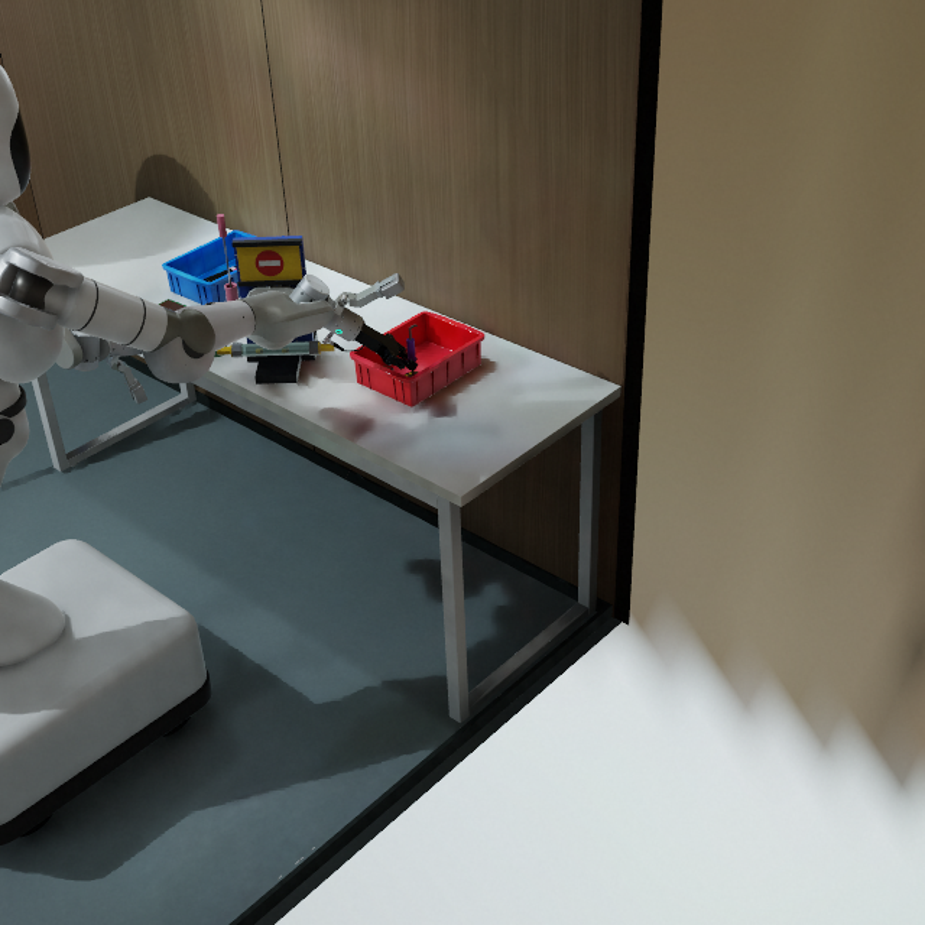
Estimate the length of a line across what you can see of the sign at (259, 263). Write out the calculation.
Physical size: about 12.9 cm
Endpoints: (238, 264), (300, 262)
Apparent size = sqrt((300 - 238)^2 + (264 - 262)^2) = 62 px
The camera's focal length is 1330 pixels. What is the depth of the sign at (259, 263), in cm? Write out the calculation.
Distance from the camera = focal length * physical size / apparent size = 1330 * 12.9 / 62 = 276.7 cm
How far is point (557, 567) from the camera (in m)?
3.18
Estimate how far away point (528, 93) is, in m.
2.58
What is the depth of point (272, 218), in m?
3.32
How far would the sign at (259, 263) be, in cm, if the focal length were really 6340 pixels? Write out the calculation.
Distance from the camera = focal length * physical size / apparent size = 6340 * 12.9 / 62 = 1319.1 cm
